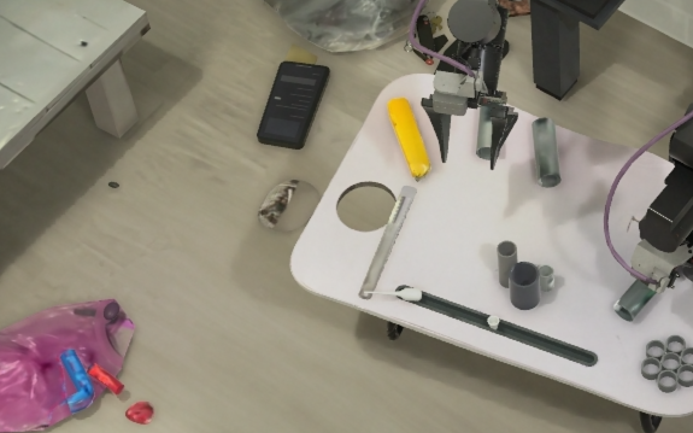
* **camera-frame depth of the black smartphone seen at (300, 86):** 3.48 meters.
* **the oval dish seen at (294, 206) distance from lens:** 3.34 meters.
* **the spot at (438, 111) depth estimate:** 2.69 meters.
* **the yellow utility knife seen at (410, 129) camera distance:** 3.08 meters.
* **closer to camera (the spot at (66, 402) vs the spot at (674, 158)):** The spot at (674, 158).
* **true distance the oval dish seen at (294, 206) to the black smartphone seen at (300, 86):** 0.23 meters.
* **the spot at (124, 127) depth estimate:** 3.46 meters.
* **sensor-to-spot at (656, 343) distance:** 2.86 meters.
